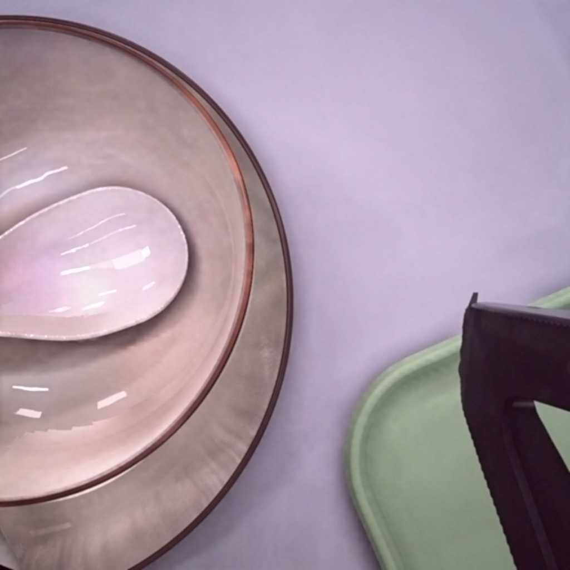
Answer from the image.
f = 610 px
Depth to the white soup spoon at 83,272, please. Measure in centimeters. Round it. approx. 19 cm
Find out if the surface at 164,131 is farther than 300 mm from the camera no
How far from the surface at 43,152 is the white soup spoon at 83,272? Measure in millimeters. approx. 41 mm
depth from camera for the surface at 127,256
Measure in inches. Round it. approx. 8 in
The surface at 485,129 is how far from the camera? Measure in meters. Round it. approx. 0.22 m
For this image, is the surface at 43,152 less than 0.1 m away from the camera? no
